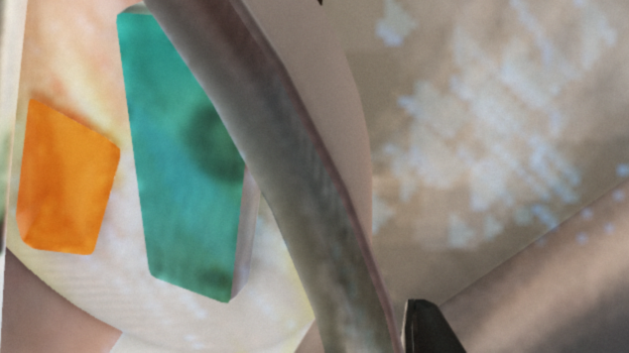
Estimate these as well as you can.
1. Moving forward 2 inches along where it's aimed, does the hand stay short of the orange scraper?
Yes.
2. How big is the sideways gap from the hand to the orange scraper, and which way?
3.0 inches left.
